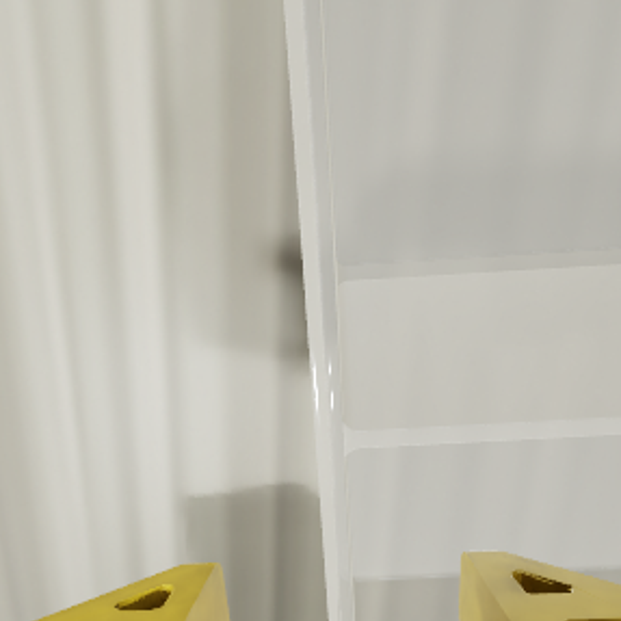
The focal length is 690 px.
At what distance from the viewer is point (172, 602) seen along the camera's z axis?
0.077 metres

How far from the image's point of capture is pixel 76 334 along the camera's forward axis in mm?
121

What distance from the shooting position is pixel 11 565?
142 mm

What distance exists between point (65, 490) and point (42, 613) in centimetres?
3.4

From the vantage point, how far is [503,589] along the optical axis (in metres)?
0.076

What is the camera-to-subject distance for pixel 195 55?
10.4 centimetres

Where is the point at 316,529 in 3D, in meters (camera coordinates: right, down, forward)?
(0.001, 0.044, 0.138)

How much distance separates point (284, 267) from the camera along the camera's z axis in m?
0.117

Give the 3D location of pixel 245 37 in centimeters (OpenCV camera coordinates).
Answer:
(-1.0, -4.0, 10.3)

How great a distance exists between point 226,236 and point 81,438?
1.94 inches

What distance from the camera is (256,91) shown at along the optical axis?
0.106 meters

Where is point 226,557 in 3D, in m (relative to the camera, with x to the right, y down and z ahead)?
(-0.017, 0.051, 0.141)

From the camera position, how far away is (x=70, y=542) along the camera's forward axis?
140mm

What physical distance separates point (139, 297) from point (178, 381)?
17mm

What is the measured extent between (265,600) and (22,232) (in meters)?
0.089

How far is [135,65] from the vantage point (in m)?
0.104
